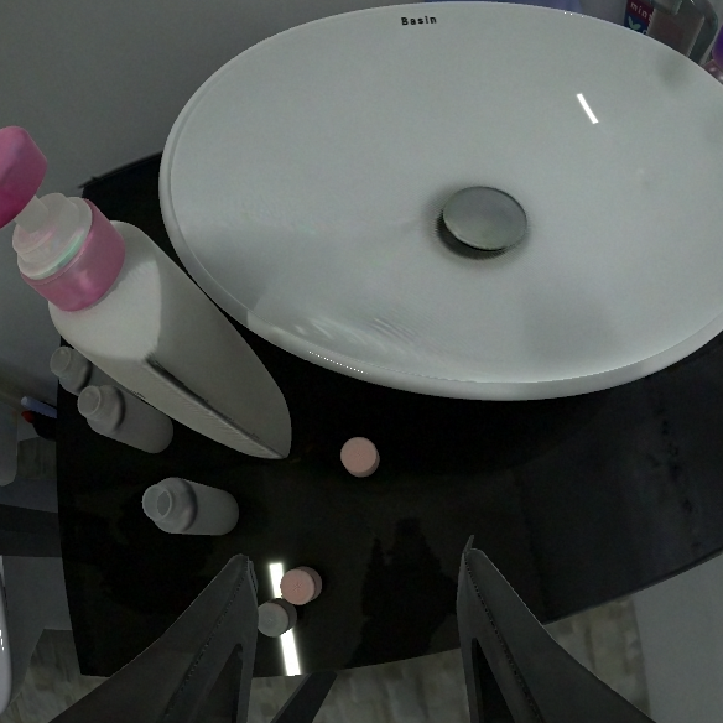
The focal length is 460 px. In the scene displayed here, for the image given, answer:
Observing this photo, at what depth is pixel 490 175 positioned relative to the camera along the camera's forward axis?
0.357 meters

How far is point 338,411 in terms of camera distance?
0.323 m

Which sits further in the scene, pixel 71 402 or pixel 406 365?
pixel 71 402

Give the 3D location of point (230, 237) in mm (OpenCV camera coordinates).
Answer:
(-70, -67, 236)

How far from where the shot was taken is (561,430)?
0.989ft

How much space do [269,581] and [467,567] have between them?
24.1cm

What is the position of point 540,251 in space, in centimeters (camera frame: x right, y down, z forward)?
(13.5, -8.4, 32.6)

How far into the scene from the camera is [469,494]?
293 millimetres

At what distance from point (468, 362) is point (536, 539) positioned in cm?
12.9

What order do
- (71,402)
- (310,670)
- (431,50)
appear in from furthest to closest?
(71,402), (431,50), (310,670)

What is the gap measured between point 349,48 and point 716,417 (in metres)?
0.411

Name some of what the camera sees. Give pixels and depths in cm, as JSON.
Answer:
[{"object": "white pump bottle", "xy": [160, 358], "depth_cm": 15.3}, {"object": "sink drain stopper", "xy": [498, 222], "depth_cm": 33.7}, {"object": "travel bottle", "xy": [140, 424], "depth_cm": 28.3}, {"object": "pink cap", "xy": [362, 456], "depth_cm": 29.0}, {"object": "white vessel sink", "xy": [649, 142], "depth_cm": 29.5}]

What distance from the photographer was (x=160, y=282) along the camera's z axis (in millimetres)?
155

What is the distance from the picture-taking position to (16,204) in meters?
0.099

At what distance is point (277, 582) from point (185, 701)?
25.5cm

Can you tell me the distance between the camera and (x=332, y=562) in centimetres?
28.6

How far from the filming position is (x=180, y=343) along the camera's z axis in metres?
0.165

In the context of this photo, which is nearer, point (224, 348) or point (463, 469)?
point (224, 348)
